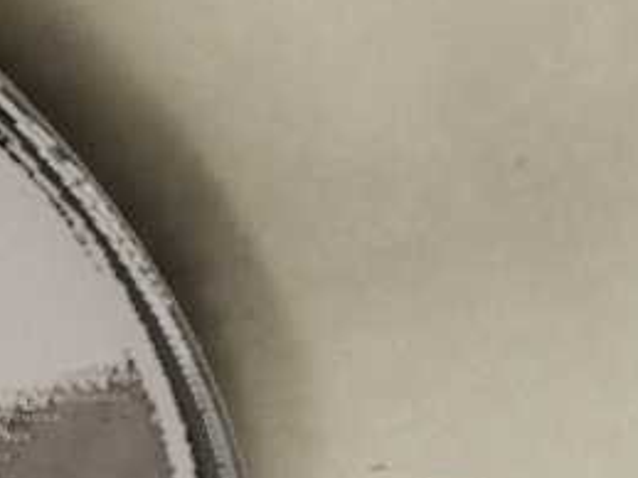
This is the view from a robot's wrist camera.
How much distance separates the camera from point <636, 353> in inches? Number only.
6.8
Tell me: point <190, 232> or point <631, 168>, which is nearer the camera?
point <631, 168>
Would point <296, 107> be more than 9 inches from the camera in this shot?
No.
